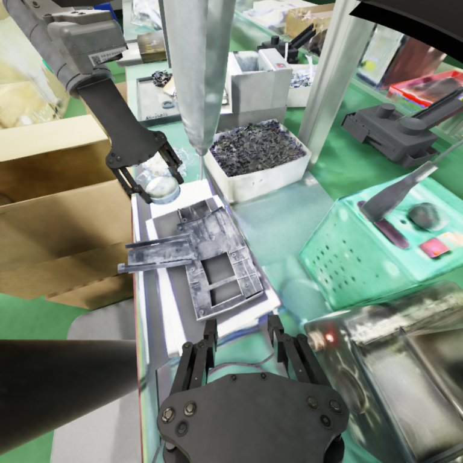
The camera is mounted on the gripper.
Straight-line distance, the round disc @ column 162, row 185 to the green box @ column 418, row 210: 30.8 cm.
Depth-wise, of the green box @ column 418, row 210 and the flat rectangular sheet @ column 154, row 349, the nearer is the green box.
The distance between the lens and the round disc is 28.7 cm.
